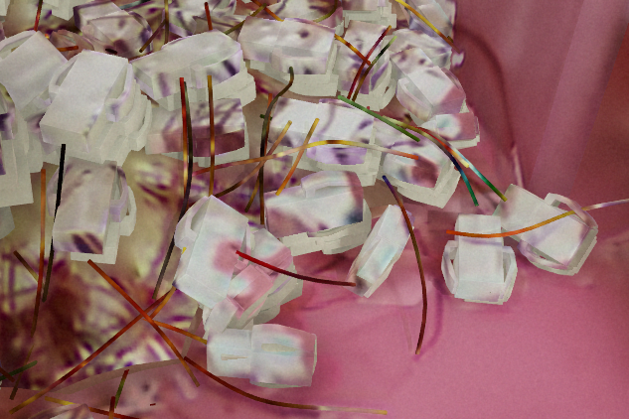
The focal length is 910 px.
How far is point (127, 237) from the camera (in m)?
0.246
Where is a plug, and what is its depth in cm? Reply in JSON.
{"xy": [74, 227], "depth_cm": 22.4}
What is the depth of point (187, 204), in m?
0.255
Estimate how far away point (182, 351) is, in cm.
24.6
